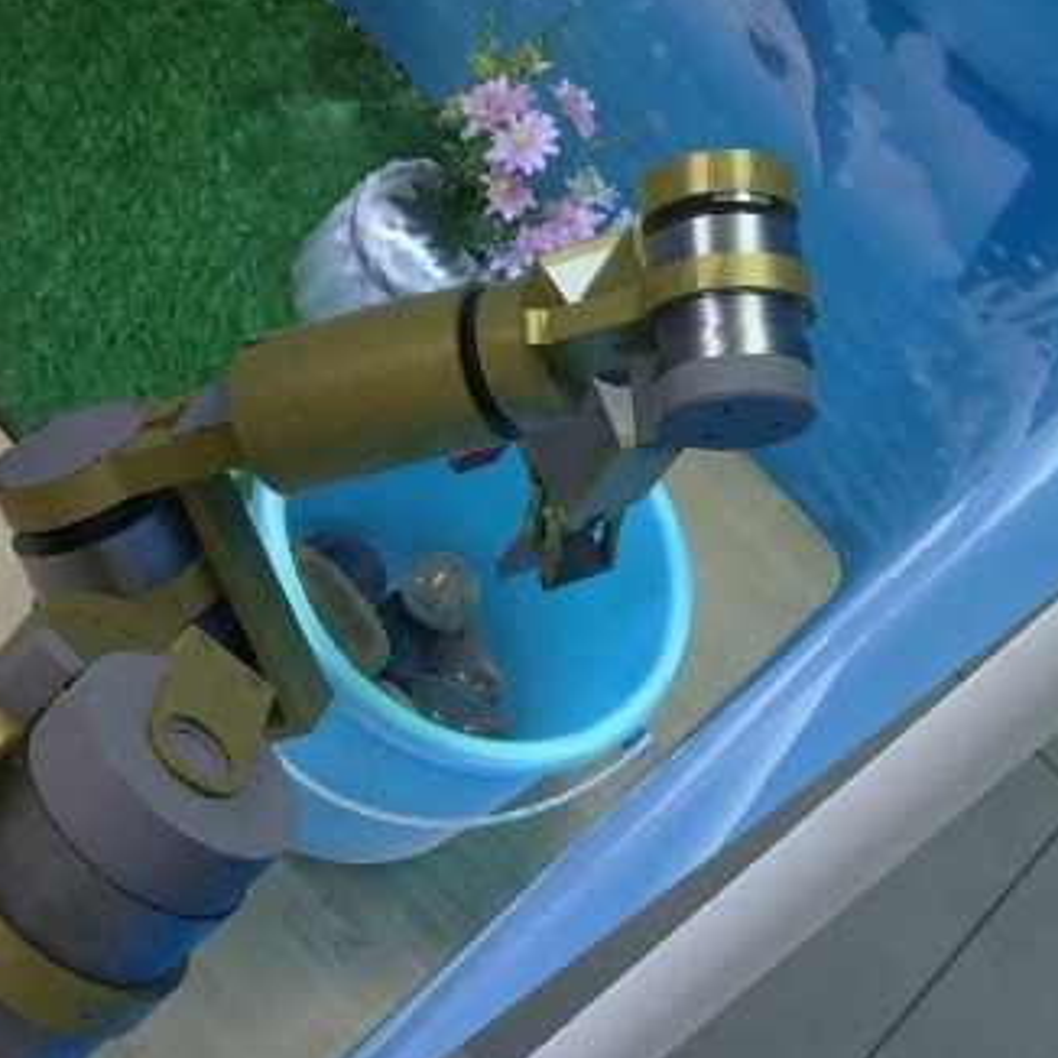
width of the round grey pebble at (x=442, y=592) (metres): 0.04
depth of the round grey pebble at (x=442, y=592) (metres): 2.47
the white pot at (x=394, y=248) observed depth (metres): 2.55
